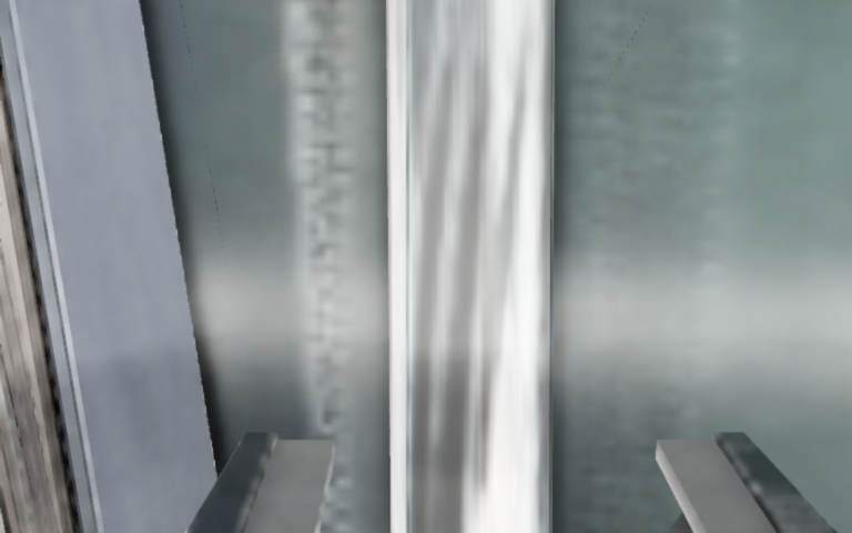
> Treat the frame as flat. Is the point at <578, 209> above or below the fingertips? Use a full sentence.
The point at <578, 209> appears above the fingertips in the frame.
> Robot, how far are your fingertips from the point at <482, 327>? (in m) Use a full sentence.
The gap from the gripper tips to the point at <482, 327> is around 0.051 m.
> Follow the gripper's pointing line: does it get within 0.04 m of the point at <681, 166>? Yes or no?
No.
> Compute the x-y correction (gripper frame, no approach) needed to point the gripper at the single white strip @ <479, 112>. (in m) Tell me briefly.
Go 0.001 m to the right and 0.046 m up.
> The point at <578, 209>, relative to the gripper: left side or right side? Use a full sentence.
To center on the point at <578, 209>, the arm must translate right.
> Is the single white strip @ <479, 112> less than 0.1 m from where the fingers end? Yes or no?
Yes.
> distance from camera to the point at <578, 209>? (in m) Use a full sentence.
The distance between the camera and the point at <578, 209> comes out to 0.197 m.
